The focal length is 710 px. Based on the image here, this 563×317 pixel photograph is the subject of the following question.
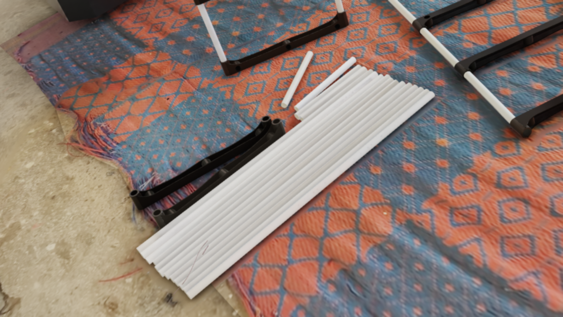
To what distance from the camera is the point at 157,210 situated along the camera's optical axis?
48.54 inches

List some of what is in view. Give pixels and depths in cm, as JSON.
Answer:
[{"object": "black crossbar", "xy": [193, 172], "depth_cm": 131.4}, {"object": "long white rod", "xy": [279, 221], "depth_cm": 116.2}]

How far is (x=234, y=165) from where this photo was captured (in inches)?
51.55

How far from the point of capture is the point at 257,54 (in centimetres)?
157.1

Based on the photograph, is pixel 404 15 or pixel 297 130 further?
pixel 404 15

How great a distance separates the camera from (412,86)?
132.5 cm

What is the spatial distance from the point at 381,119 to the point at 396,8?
379mm

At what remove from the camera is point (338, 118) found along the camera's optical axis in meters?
1.323

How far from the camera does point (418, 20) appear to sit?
4.809 feet

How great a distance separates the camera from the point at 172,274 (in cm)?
114.1

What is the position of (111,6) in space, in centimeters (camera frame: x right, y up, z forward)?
(-46.6, 41.4, 193.1)

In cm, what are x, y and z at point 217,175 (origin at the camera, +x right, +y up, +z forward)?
(-11.8, -3.1, 129.2)

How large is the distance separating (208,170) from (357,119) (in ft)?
0.965

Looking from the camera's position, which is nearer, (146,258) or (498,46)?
(146,258)

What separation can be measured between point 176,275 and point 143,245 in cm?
10.7

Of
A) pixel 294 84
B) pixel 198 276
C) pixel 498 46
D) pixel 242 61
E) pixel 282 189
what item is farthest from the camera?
pixel 242 61

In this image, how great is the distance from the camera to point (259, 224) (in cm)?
117.3

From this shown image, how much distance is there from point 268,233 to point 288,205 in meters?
0.060
